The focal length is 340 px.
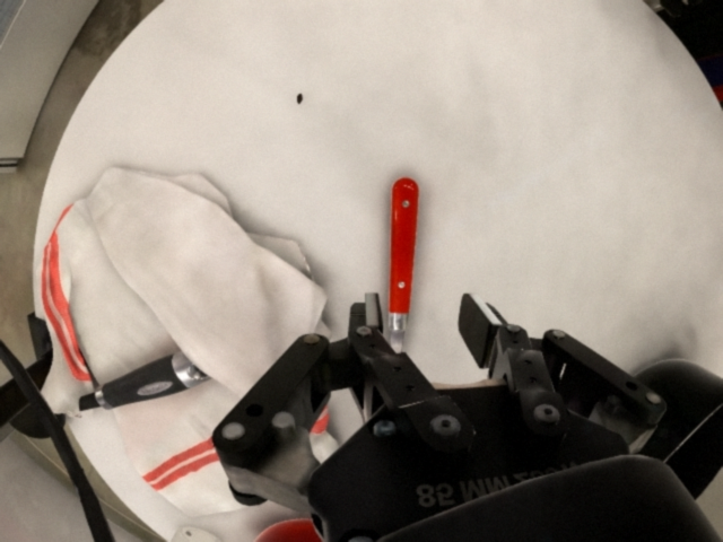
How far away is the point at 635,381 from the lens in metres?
0.082

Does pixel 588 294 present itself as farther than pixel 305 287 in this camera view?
Yes

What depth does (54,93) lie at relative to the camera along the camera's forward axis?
2.529ft

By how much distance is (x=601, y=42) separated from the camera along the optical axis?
0.585ft

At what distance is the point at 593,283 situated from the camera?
0.752ft

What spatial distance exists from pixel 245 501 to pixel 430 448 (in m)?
0.053

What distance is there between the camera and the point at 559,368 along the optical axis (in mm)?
112

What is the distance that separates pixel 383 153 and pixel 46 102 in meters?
1.481

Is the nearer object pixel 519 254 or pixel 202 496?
pixel 519 254

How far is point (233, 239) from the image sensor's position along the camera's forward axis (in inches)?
7.80

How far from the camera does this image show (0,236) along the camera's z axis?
35.05 inches

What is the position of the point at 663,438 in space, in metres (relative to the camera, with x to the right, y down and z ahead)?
(0.246, 0.137, 0.170)

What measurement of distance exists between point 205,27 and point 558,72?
10.07 inches

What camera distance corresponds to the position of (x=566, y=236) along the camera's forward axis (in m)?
0.219

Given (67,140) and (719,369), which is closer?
(67,140)

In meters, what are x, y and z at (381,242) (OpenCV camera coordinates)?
(0.013, -0.019, 0.217)

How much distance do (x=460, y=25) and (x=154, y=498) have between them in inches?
21.86
